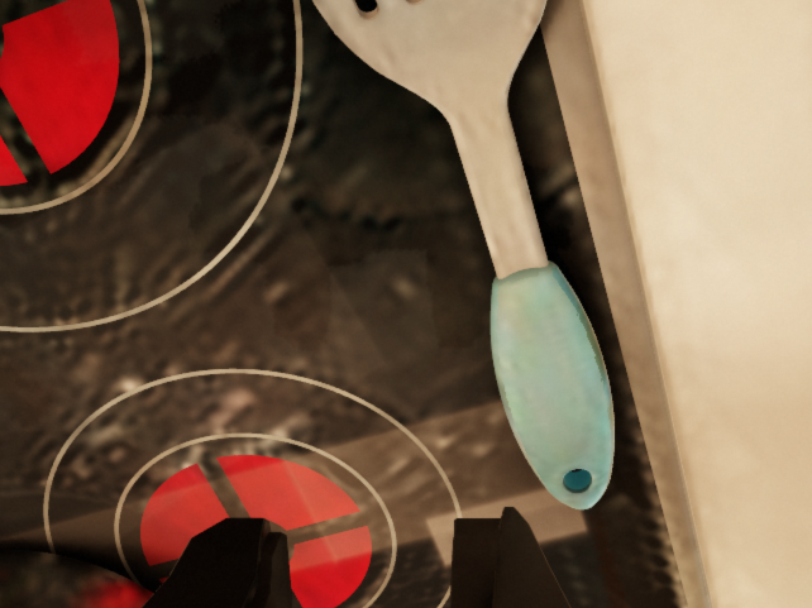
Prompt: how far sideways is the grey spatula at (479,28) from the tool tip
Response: right: 1.7 cm

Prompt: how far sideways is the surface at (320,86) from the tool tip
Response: left: 0.7 cm

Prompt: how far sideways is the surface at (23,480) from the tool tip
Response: left: 7.4 cm

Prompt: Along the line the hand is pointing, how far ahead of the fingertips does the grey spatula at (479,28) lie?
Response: 3.7 cm

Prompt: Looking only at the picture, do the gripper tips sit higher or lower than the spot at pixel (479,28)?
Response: lower

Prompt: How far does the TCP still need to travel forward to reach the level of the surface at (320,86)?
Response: 4.2 cm

